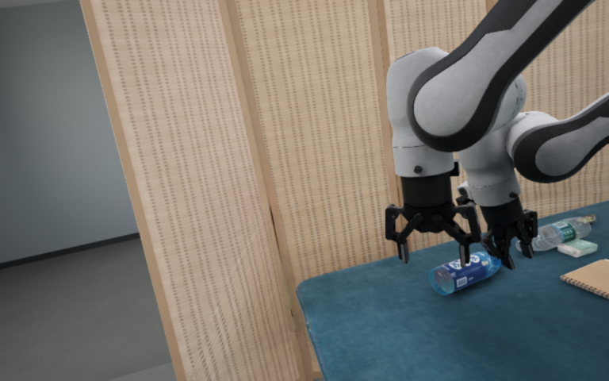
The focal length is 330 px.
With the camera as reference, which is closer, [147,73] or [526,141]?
[526,141]

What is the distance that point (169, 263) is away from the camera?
1.121 meters

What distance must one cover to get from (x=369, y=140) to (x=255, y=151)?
0.441 m

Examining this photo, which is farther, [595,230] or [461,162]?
[595,230]

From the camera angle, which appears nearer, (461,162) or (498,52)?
(498,52)

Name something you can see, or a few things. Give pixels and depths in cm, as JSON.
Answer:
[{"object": "tan notebook", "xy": [599, 277], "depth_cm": 76.3}, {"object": "clear water bottle", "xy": [548, 235], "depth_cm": 91.2}]

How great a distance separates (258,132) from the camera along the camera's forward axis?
1.238 m

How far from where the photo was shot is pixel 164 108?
42.31 inches

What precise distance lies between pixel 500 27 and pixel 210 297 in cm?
117.0

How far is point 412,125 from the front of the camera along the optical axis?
0.391m

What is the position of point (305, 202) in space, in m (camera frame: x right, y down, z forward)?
(0.005, 0.046, 1.310)

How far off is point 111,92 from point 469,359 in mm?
1158

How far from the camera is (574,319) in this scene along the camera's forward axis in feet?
2.178

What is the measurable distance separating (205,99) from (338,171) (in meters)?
0.557

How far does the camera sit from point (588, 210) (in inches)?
44.92

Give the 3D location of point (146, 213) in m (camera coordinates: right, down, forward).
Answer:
(-0.520, 0.074, 1.074)

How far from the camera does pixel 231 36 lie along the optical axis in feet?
3.804

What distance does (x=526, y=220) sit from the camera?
2.330ft
